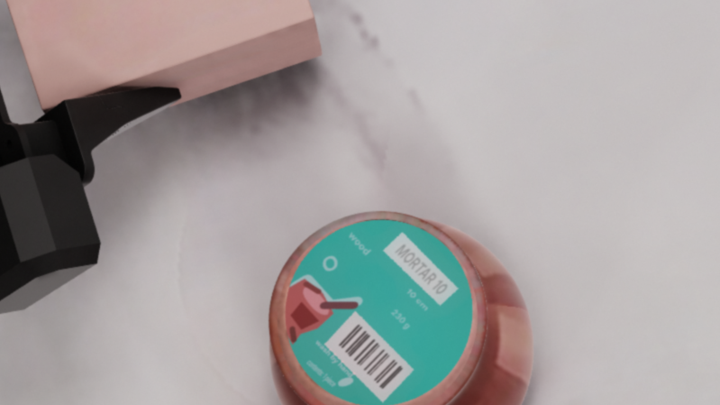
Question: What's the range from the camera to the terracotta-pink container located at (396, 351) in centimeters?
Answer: 91 cm

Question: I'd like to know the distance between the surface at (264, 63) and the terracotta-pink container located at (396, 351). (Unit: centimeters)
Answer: 15 cm

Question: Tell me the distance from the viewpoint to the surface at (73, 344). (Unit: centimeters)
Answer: 103 cm

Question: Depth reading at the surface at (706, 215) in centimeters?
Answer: 101 cm

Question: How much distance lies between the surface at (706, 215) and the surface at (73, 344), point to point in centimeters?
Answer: 24 cm

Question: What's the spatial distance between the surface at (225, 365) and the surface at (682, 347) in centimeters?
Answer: 17 cm

